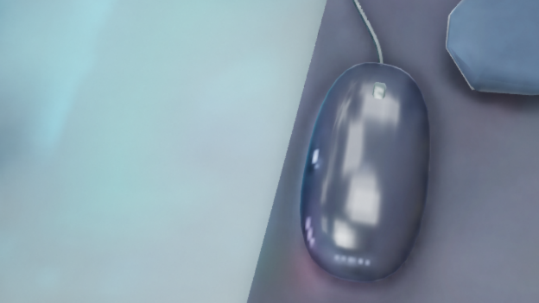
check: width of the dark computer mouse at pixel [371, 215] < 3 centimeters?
no
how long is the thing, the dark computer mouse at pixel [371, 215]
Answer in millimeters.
107
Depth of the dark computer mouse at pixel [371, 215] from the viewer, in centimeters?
30.4
